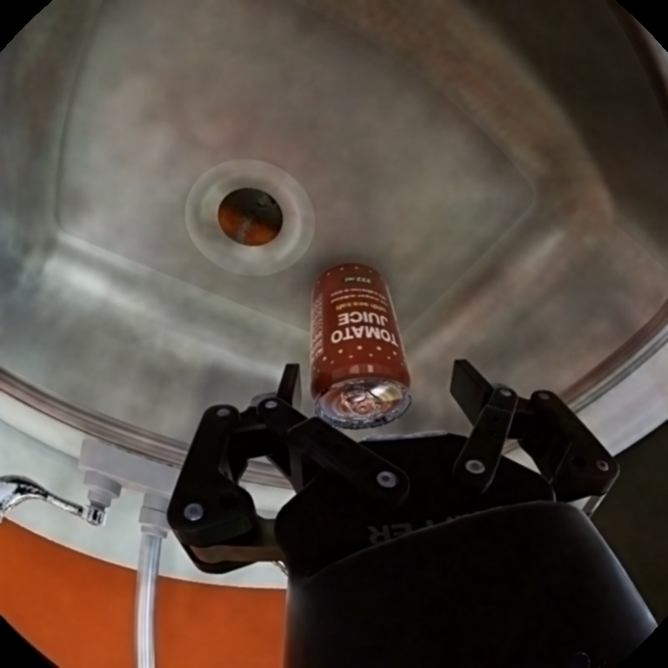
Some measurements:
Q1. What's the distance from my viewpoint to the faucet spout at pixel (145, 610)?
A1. ~12.5 centimeters

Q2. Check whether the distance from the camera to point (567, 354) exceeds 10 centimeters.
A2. Yes

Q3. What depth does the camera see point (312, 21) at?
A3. ~9.4 centimeters

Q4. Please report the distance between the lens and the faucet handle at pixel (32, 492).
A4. ~12.1 centimeters

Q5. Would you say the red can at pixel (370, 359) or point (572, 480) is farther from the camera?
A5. The red can at pixel (370, 359)

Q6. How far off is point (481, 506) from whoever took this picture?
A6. ~6.4 centimeters

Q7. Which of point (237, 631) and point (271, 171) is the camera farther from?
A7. Point (237, 631)

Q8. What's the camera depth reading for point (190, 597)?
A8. ~21.5 centimeters

